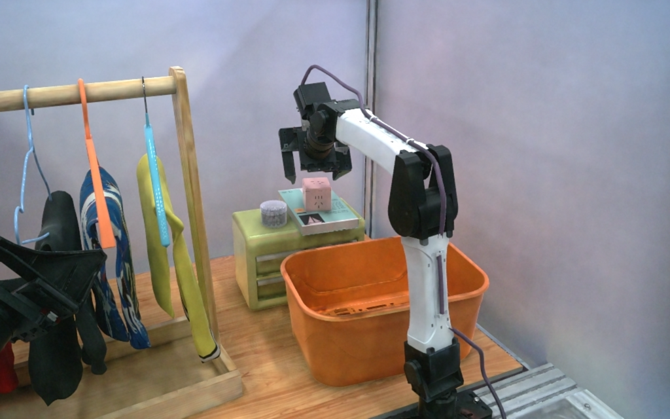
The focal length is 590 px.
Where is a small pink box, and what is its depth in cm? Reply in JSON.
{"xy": [317, 200], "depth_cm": 133.2}
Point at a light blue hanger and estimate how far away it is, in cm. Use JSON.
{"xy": [156, 183], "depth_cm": 81.7}
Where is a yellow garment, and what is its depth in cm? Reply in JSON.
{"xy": [193, 308], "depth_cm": 95.5}
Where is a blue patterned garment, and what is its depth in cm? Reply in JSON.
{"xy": [110, 311], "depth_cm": 92.6}
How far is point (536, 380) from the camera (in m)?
1.127
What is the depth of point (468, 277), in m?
1.221
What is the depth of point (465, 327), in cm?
113.6
